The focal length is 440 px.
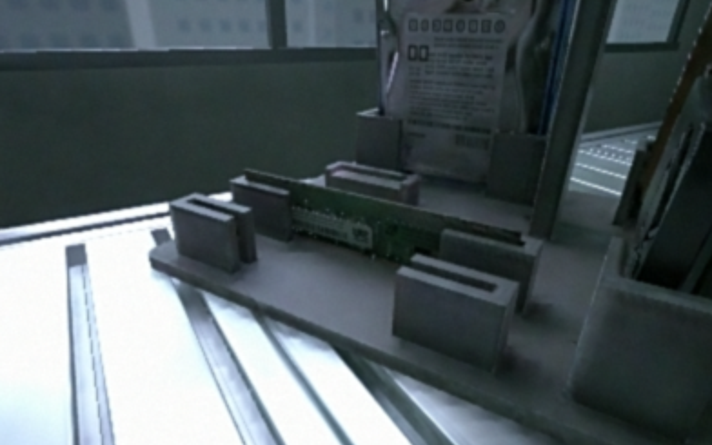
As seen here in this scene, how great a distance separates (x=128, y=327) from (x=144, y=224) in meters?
0.101

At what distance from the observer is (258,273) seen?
0.186 m

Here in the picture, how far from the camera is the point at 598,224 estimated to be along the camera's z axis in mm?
240

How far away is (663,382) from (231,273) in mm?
152

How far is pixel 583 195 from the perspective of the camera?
0.928 ft

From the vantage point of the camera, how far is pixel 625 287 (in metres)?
0.104

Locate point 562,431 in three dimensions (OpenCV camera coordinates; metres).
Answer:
(0.056, 0.057, 0.114)

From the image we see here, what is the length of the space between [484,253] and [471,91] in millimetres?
134

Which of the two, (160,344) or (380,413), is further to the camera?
(160,344)

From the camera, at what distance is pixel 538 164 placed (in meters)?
0.253

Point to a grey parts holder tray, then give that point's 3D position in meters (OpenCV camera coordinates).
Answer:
[491, 327], at (0.040, 0.031, 0.126)

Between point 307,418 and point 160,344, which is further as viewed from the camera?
point 160,344

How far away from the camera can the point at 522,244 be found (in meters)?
0.162

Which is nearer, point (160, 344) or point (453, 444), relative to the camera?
point (453, 444)

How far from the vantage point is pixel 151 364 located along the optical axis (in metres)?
0.144

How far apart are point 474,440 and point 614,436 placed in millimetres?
36

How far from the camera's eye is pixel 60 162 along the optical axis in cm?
175.3

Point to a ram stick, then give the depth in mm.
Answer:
(375, 229), 190 mm

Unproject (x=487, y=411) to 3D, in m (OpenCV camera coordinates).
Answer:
(0.039, 0.057, 0.127)
